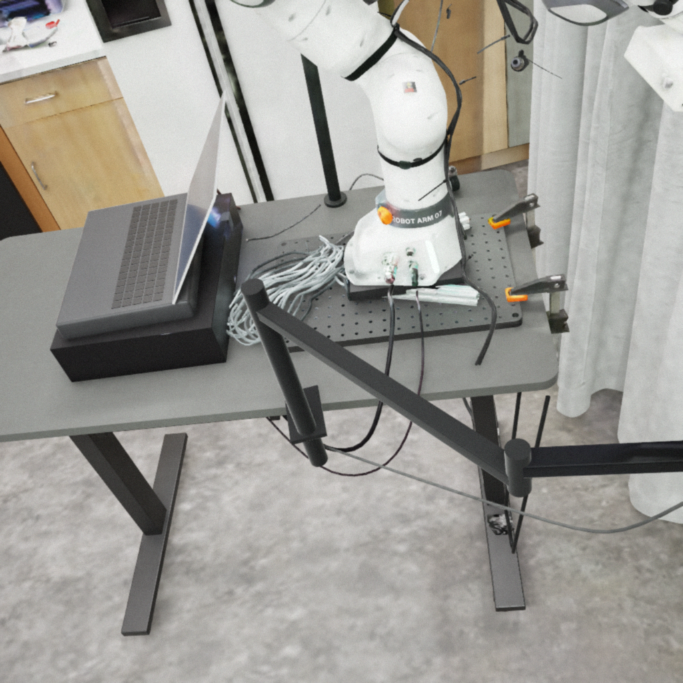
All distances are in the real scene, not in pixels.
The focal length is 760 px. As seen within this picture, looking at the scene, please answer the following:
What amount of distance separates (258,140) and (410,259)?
1417 mm

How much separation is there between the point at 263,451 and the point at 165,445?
30.0cm

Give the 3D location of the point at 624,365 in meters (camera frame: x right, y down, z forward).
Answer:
(0.782, 0.065, 2.096)

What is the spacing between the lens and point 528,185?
203.2cm

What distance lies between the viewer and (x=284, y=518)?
2148mm

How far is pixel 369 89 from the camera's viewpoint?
1.16m

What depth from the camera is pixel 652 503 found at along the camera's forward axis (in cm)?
186.5

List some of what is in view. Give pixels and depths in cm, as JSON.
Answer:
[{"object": "laptop", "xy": [157, 284], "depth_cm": 135.5}, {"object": "black box", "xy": [148, 345], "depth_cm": 134.6}]

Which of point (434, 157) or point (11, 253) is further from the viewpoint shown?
point (11, 253)

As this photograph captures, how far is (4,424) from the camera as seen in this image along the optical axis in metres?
1.38

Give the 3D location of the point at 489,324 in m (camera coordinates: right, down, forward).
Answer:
(0.255, -0.029, 1.310)

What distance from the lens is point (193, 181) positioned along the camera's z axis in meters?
1.50

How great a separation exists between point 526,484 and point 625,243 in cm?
120.8

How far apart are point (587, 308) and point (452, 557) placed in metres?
0.72

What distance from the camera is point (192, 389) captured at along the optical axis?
135.0 centimetres

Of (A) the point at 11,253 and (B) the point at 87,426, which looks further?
(A) the point at 11,253

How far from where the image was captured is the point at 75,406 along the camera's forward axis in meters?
1.37
